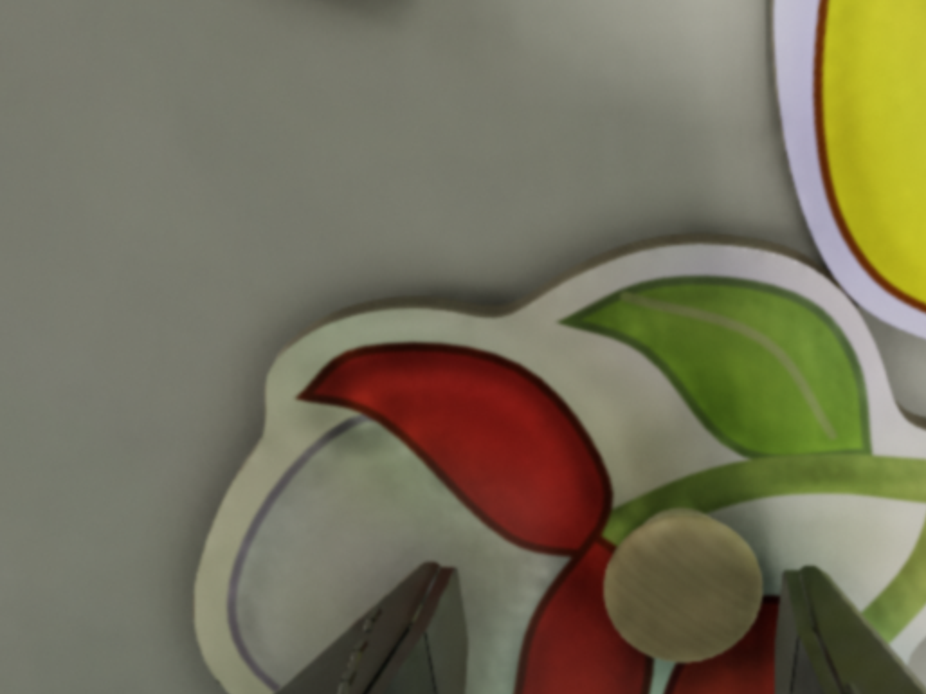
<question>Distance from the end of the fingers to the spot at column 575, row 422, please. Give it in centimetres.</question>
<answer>1.8cm.</answer>
